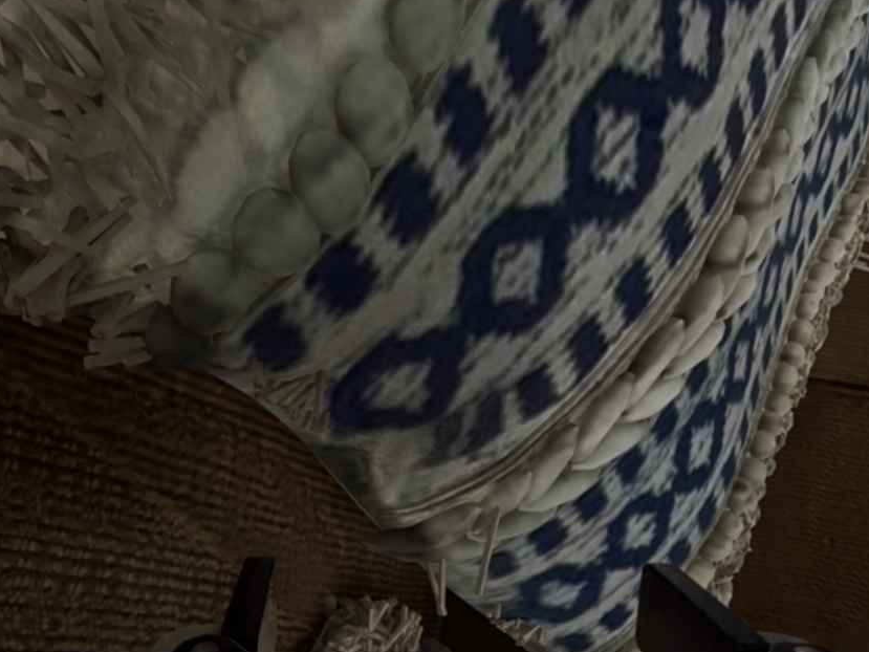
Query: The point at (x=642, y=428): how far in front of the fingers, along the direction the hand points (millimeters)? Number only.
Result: 47
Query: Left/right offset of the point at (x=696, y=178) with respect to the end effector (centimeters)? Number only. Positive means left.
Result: -7.6
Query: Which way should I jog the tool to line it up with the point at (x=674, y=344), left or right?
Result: right
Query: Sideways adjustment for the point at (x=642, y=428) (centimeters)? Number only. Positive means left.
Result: -7.0
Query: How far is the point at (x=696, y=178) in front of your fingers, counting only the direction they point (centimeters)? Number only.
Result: 3.8
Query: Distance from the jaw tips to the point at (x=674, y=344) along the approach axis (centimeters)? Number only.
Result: 3.8
